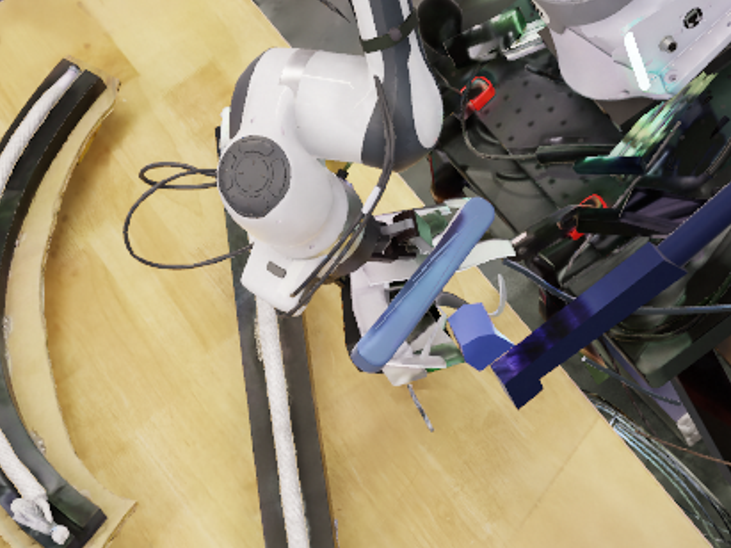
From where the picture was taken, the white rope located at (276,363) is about 3.28 metres away.
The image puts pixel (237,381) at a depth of 3.38 metres.
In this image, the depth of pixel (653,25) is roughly 3.28 metres.
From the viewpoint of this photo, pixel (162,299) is 3.49 metres away.
